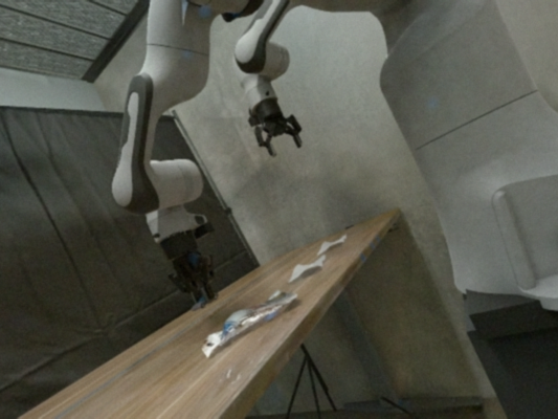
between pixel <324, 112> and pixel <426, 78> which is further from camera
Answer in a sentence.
In terms of distance to the camera, between pixel <324, 112> and pixel <426, 78> the larger belongs to pixel <324, 112>.
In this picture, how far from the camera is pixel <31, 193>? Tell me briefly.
Measured from the camera, pixel <31, 193> is 0.95 m away.
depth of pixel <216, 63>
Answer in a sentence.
From the viewpoint of this photo, pixel <216, 63> is 1.62 m away.
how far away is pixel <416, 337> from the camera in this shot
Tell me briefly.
The camera is separated from pixel <416, 337> by 1.33 m.
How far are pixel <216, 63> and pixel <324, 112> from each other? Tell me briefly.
From pixel <216, 63> to pixel <324, 112> it is 0.66 m.
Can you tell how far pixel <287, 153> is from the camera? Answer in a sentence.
From the look of it, pixel <287, 153> is 1.50 m from the camera.
